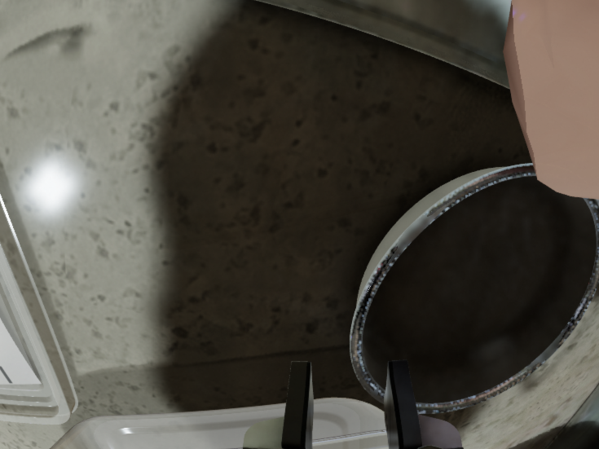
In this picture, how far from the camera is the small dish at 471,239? 16.6 cm.
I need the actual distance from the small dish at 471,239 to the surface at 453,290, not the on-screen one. 2.8 cm.
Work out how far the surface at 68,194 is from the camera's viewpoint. 13.3 cm.
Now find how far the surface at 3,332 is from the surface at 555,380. 35.2 cm.
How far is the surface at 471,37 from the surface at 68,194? 15.7 cm.
